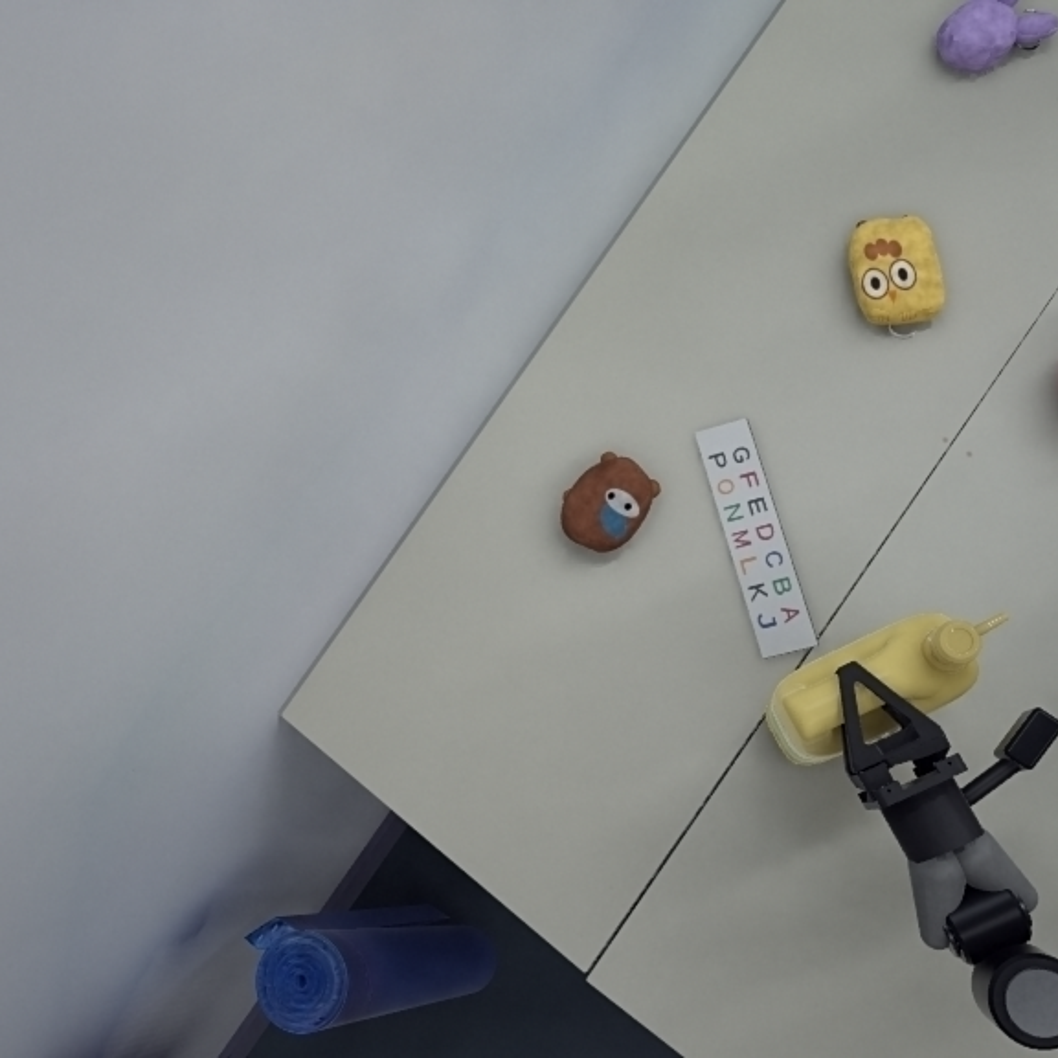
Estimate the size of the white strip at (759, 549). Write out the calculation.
Physical size ≈ 23.2 cm
Edges: (721, 424), (791, 651)
Apparent size = √((791 - 721)² + (651 - 424)²) = 238 px
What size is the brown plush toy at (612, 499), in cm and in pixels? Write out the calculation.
Physical size ≈ 9.4 cm
Edges: (573, 539), (642, 470)
Apparent size = √((642 - 573)² + (539 - 470)²) = 98 px
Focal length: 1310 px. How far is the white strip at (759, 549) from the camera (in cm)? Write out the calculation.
Depth = focal length × physical size / apparent size = 1310 × 23.2 / 238 = 127.7 cm
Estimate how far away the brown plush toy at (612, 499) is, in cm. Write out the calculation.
Depth = focal length × physical size / apparent size = 1310 × 9.4 / 98 = 125.7 cm
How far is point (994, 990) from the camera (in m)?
0.90
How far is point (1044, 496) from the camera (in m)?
1.19
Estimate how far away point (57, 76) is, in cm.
63.9
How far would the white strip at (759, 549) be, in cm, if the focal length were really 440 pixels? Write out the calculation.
Depth = focal length × physical size / apparent size = 440 × 23.2 / 238 = 42.9 cm
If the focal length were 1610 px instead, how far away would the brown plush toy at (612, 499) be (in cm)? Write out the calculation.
Depth = focal length × physical size / apparent size = 1610 × 9.4 / 98 = 154.4 cm
